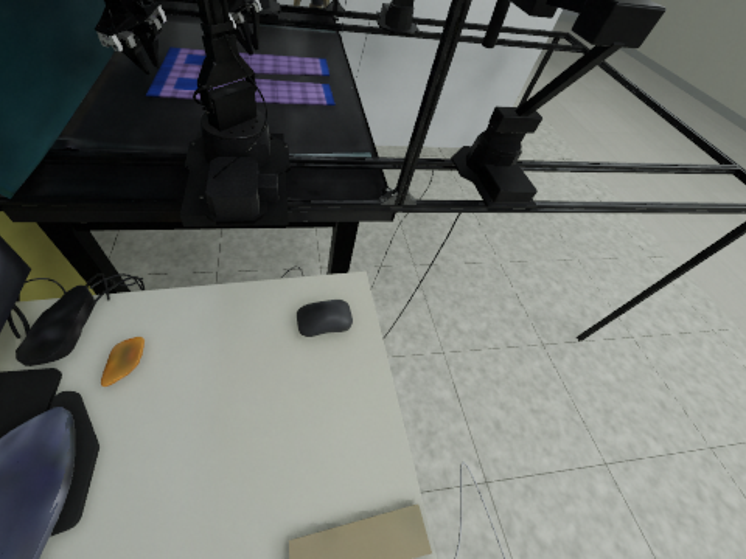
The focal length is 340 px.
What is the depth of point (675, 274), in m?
1.086
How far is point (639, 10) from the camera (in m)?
0.458
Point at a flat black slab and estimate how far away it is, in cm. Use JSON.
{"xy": [66, 401], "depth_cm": 43.3}
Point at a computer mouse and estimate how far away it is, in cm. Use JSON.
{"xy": [336, 312], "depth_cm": 52.6}
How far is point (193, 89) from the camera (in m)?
0.908
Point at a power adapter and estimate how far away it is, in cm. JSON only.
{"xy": [70, 317], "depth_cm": 47.8}
